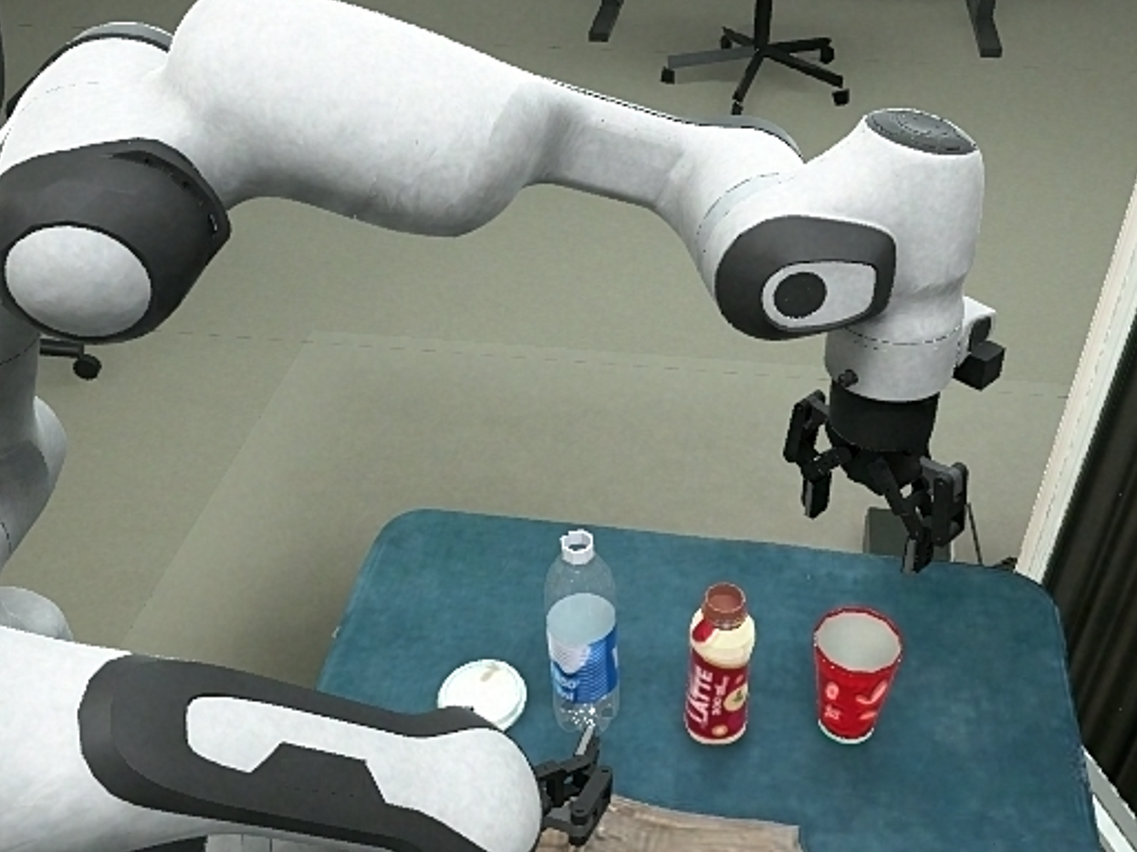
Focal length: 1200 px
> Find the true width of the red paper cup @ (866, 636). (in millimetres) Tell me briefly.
That'd be about 66 millimeters.
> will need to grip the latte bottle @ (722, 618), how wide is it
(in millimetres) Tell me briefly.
Looks like 49 millimeters.
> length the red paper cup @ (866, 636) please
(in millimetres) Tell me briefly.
It's about 122 millimeters long.
